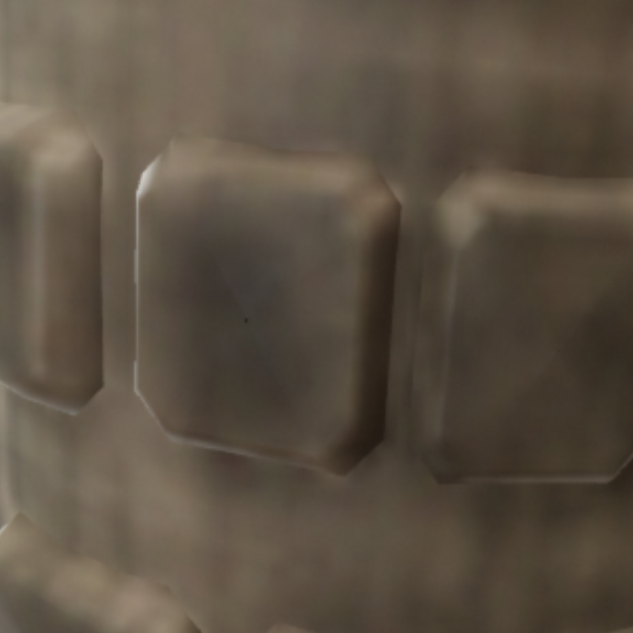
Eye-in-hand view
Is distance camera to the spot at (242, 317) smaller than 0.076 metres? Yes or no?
Yes

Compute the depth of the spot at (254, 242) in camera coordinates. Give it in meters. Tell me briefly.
The depth of the spot at (254, 242) is 0.040 metres.

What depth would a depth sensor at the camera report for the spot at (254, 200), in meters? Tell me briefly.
The depth of the spot at (254, 200) is 0.039 metres.

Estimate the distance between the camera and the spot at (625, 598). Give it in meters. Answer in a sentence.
Relative to the camera, the spot at (625, 598) sits at a depth of 0.046 metres.

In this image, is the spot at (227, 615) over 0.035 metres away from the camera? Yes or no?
Yes

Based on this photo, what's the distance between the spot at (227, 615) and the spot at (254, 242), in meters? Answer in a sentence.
Between the spot at (227, 615) and the spot at (254, 242), the distance is 0.018 metres.

